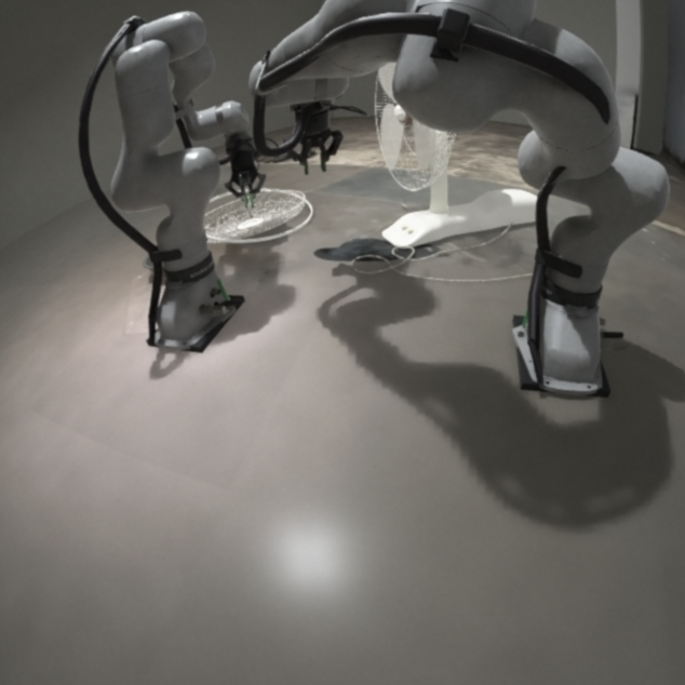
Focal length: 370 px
(1) Where along the depth axis is the spot at pixel (603,323), counting from the camera, in m? Return JSON.
Solution: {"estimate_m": 0.570}
(2) Of the two, the spot at pixel (620,163) and the spot at pixel (558,349), which is closest to the camera? Return JSON.
Solution: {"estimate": "spot at pixel (620,163)"}
(3) The spot at pixel (86,116) or the spot at pixel (249,199), farther from camera? Return JSON.
Solution: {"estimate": "spot at pixel (249,199)"}
